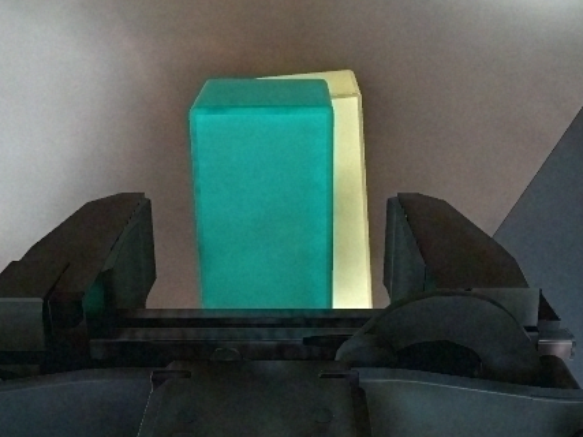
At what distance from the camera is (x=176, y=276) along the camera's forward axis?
21.8 centimetres

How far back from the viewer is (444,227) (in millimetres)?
132

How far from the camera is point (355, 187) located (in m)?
0.176

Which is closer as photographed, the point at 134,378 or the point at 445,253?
the point at 134,378

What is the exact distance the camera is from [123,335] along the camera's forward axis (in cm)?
11.2

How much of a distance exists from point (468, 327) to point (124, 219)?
7.1 cm

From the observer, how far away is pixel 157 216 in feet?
0.688

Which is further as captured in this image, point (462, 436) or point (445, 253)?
point (445, 253)

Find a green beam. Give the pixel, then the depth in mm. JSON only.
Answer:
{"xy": [247, 145], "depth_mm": 142}

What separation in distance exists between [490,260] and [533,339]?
0.017 metres

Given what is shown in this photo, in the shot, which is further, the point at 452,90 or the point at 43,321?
the point at 452,90

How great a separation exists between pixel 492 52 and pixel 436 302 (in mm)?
114

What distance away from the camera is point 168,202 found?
0.683 ft

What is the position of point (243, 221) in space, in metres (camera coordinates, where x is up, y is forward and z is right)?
(-0.001, 0.148, -0.010)

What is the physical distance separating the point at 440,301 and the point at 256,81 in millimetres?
82

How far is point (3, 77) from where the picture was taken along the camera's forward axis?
0.635ft

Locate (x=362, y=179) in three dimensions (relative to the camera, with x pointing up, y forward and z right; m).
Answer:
(0.010, 0.175, 0.018)

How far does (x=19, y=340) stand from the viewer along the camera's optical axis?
4.20 inches
